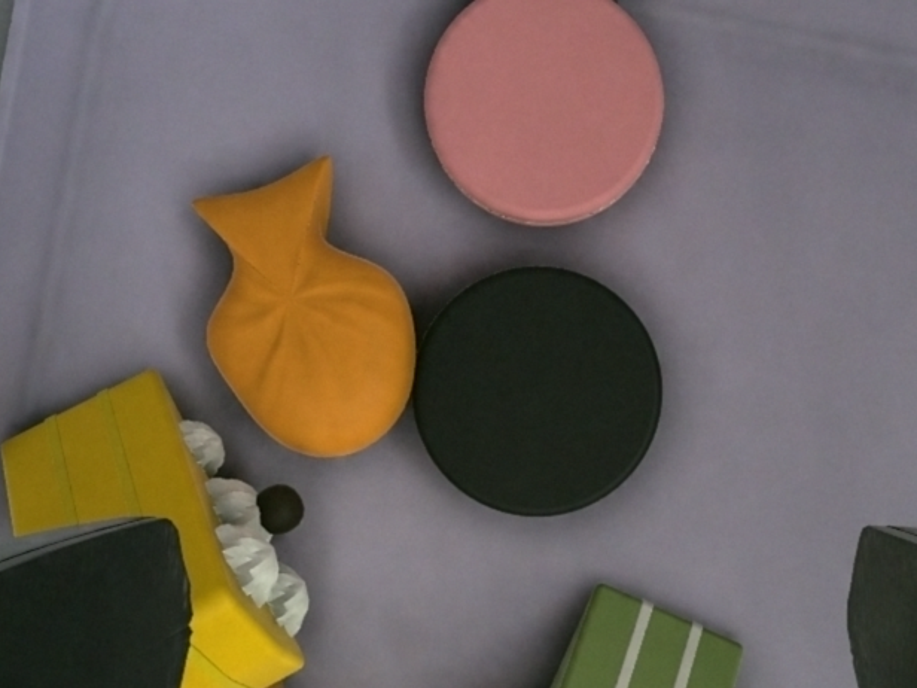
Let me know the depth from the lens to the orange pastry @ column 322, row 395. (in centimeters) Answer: 20.3 cm
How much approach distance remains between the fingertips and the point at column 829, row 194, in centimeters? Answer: 12.7 cm
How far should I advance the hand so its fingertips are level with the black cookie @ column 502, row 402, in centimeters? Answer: 9.0 cm
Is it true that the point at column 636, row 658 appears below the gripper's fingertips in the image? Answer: yes
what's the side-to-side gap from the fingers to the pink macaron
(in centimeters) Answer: right by 0.5 cm
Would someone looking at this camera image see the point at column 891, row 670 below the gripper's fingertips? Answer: yes
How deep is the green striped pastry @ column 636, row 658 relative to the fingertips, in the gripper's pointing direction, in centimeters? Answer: 6.0 cm
